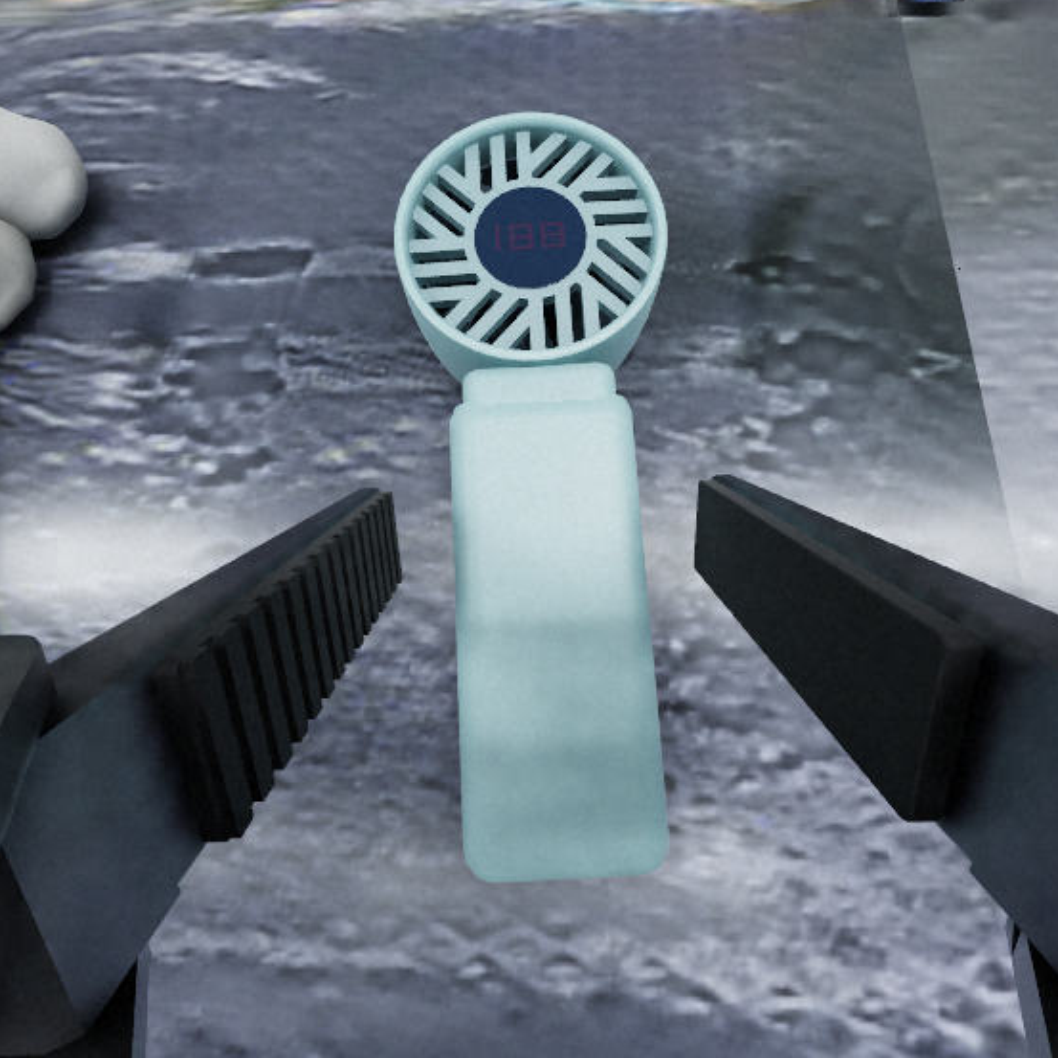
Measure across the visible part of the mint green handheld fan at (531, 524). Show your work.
Real size: about 17.8 cm
Endpoints: (530, 113), (532, 881)
Size in the image = sqrt((532 - 530)^2 + (881 - 113)^2) = 768 px
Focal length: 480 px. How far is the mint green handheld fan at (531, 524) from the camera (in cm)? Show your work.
Depth = focal length * real size / size in the image = 480 * 17.8 / 768 = 11.1 cm
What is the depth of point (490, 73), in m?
0.166
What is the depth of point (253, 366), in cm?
14.5
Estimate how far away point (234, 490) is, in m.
0.137
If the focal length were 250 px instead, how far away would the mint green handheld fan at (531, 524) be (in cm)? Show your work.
Depth = focal length * real size / size in the image = 250 * 17.8 / 768 = 5.8 cm
